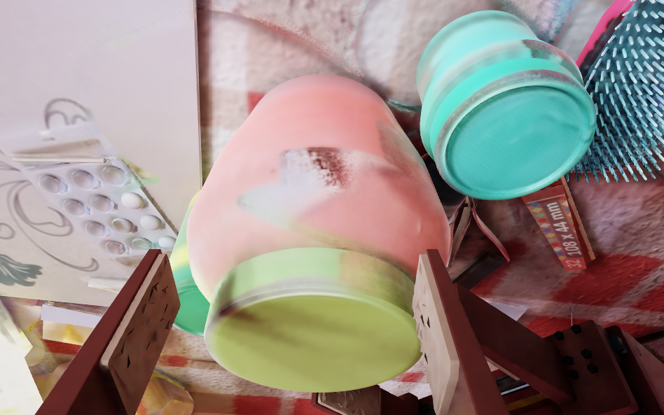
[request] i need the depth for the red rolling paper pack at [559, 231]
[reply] The camera is 30.0cm from the red rolling paper pack at [559, 231].
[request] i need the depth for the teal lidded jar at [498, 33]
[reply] The camera is 17.4cm from the teal lidded jar at [498, 33].
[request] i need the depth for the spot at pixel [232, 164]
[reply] The camera is 15.9cm from the spot at pixel [232, 164].
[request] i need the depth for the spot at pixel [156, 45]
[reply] The camera is 20.6cm from the spot at pixel [156, 45].
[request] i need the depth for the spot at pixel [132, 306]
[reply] The camera is 10.7cm from the spot at pixel [132, 306].
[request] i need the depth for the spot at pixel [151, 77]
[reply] The camera is 21.8cm from the spot at pixel [151, 77].
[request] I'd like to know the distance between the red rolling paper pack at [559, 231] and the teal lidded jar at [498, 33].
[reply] Roughly 18.2cm.
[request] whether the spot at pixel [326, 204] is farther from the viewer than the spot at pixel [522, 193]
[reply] nope
